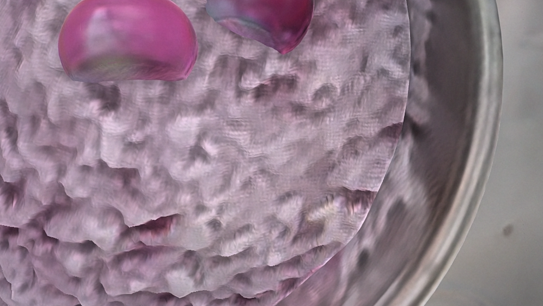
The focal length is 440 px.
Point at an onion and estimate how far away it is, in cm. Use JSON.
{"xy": [107, 49], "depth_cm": 14.3}
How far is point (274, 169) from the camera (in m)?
0.181
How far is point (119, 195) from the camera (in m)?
0.165
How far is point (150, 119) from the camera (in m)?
0.163
